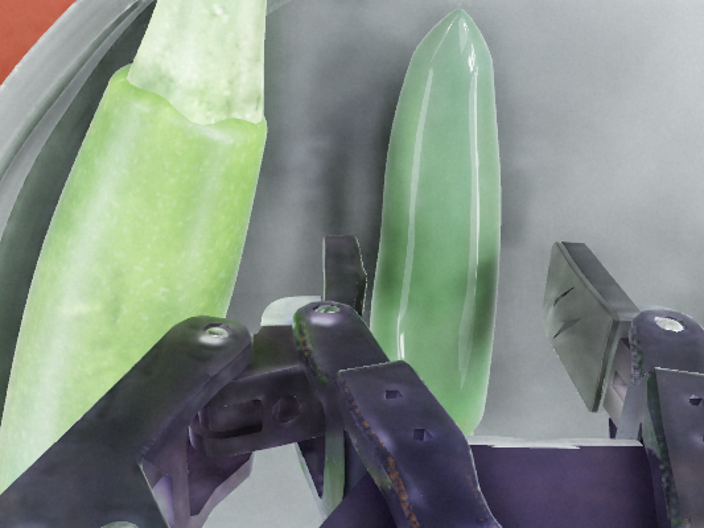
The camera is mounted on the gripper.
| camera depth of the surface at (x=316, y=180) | 7.1 inches. |
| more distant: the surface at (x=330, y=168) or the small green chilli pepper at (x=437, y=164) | The surface at (x=330, y=168). |
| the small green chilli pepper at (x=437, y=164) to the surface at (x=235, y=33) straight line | 2.0 inches. |
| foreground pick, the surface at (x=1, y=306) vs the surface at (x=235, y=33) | The surface at (x=235, y=33). |
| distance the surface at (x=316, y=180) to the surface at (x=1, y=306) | 3.5 inches. |
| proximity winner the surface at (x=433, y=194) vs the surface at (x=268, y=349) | The surface at (x=268, y=349). |
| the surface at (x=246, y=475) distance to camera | 4.9 inches. |
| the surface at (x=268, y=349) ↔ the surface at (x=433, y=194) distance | 2.2 inches. |
